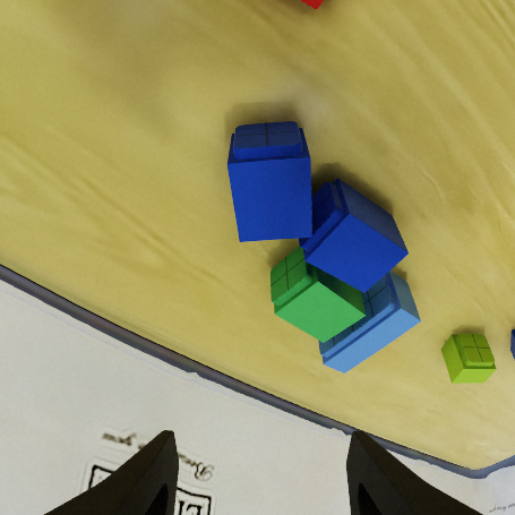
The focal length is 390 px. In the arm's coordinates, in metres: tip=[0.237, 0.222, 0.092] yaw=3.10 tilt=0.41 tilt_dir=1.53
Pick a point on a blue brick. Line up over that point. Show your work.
Blue brick: at (258, 176)
Going straight down, the gripper lands at: (262, 238)
Offset right in the picture ~ -0.001 m
Offset up in the picture ~ 0.031 m
Picture right, in the arm's axes = (cos(yaw), sin(yaw)) = (cos(3.10), sin(3.10)) = (-0.999, 0.042)
Picture up, in the arm's axes = (-sin(yaw), cos(yaw)) = (-0.042, -0.999)
Move = offset right * picture right + offset up * picture up = -0.001 * (-0.999, 0.042) + 0.031 * (-0.042, -0.999) = (0.000, -0.031) m
New position = tip + move = (0.237, 0.222) + (0.000, -0.031) = (0.237, 0.191) m
Distance to move = sqrt(0.000**2 + (-0.031)**2) = 0.031 m
Lined up already (within 0.02 m)? 0.031 >= 0.02, so no
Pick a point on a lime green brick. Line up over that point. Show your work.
Lime green brick: at (462, 351)
Going straight down, the gripper lands at: (262, 238)
Offset right in the picture ~ 0.146 m
Offset up in the picture ~ -0.106 m
Picture right, in the arm's axes = (cos(yaw), sin(yaw)) = (cos(3.10), sin(3.10)) = (-0.999, 0.042)
Picture up, in the arm's axes = (-sin(yaw), cos(yaw)) = (-0.042, -0.999)
Move = offset right * picture right + offset up * picture up = 0.146 * (-0.999, 0.042) + (-0.106) * (-0.042, -0.999) = (-0.141, 0.112) m
New position = tip + move = (0.237, 0.222) + (-0.141, 0.112) = (0.096, 0.334) m
Distance to move = sqrt((-0.141)**2 + 0.112**2) = 0.180 m
Lined up already (within 0.02 m)? 0.180 >= 0.02, so no
